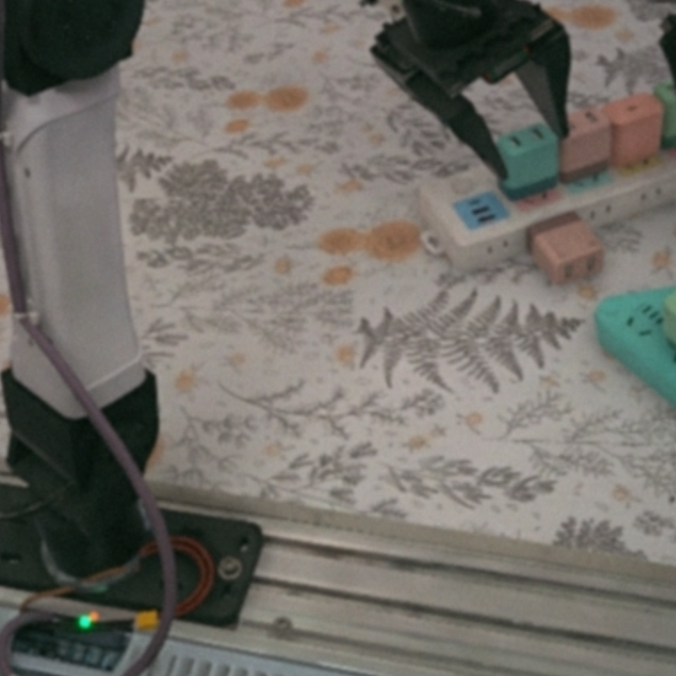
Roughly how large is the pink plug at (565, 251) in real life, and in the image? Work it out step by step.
Real span ≈ 5.1 cm
Endpoints: (553, 216), (576, 280)
Span in pixels = sqrt((576 - 553)^2 + (280 - 216)^2) = 68 px
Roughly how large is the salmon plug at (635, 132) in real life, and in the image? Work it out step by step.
Real span ≈ 4.9 cm
Endpoints: (630, 96), (639, 161)
Span in pixels = sqrt((639 - 630)^2 + (161 - 96)^2) = 66 px
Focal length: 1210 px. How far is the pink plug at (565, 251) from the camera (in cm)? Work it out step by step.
Depth = focal length * real span / span in pixels = 1210 * 5.1 / 68 = 90.8 cm
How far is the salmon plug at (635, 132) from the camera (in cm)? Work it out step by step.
Depth = focal length * real span / span in pixels = 1210 * 4.9 / 66 = 89.8 cm
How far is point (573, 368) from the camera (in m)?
0.824
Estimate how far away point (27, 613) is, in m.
0.741
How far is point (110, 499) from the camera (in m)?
0.689
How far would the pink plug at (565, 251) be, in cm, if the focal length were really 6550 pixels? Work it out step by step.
Depth = focal length * real span / span in pixels = 6550 * 5.1 / 68 = 491.2 cm
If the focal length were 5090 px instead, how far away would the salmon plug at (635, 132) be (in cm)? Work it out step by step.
Depth = focal length * real span / span in pixels = 5090 * 4.9 / 66 = 377.9 cm
